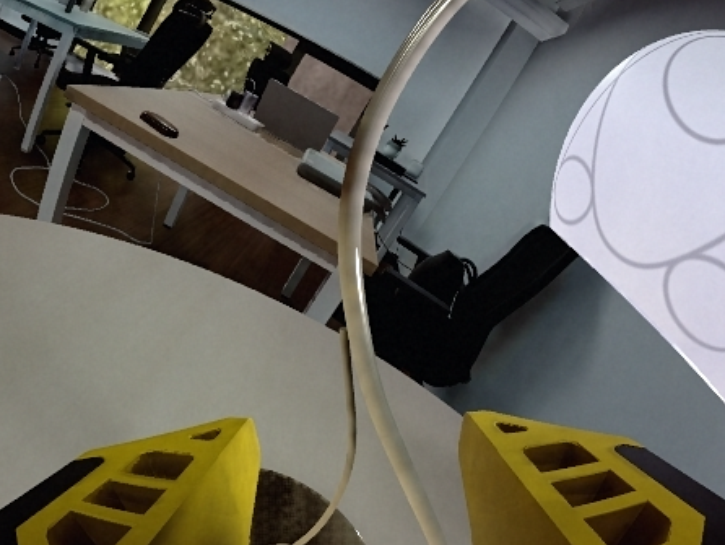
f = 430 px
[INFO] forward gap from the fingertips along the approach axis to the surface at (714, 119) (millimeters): 15
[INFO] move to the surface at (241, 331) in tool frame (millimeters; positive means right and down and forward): -117, +170, +308
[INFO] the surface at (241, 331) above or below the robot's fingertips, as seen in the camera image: above
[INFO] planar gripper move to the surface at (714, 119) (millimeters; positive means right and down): +88, -75
